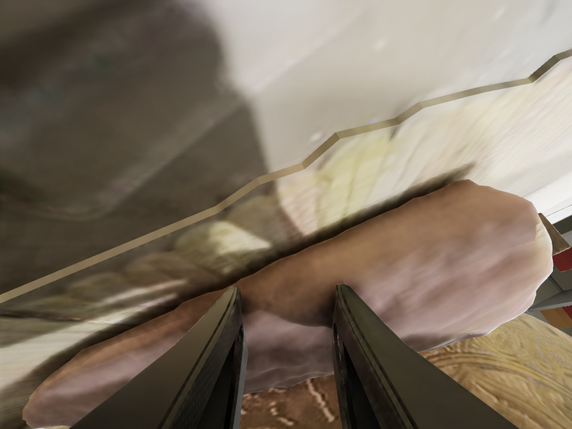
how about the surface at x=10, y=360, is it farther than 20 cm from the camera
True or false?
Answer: False
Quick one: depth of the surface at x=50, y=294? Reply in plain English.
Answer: 6.7 cm or so.
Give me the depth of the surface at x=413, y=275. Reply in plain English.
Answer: Depth: 9.6 cm.
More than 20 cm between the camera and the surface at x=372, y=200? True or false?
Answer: False
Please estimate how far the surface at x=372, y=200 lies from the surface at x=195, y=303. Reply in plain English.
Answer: ~7.4 cm
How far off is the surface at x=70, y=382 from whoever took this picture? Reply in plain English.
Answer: It's roughly 10.1 cm from the lens.
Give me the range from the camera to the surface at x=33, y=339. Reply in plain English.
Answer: I'd say 8.7 cm.
